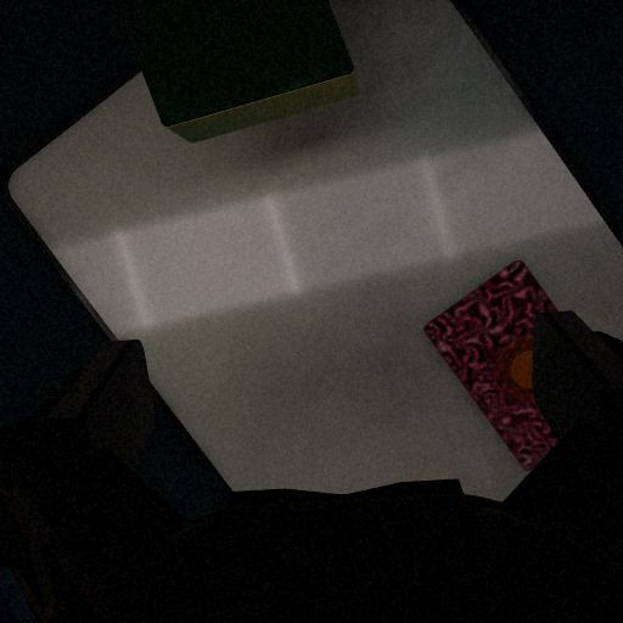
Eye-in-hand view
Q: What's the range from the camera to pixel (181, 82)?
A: 8.7 inches.
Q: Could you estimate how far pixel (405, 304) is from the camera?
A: 12.8 inches.
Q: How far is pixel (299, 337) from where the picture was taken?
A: 12.9 inches.
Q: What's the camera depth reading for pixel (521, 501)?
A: 2.9 inches.
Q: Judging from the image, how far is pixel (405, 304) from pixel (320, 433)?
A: 3.0 inches.
